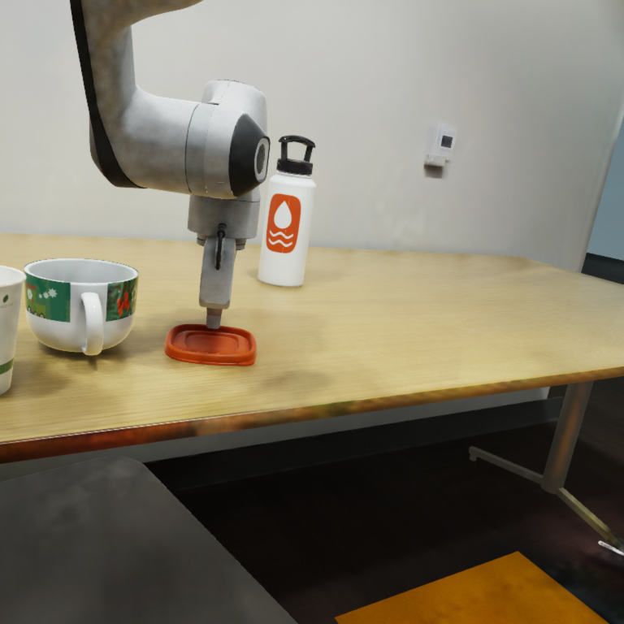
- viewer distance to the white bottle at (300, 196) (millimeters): 1004
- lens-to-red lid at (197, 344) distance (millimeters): 678
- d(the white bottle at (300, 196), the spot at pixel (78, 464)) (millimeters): 752
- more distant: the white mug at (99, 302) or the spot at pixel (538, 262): spot at pixel (538, 262)
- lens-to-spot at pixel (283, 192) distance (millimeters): 1002
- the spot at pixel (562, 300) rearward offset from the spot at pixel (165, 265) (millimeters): 226
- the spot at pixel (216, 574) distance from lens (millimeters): 258
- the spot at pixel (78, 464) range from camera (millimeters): 328
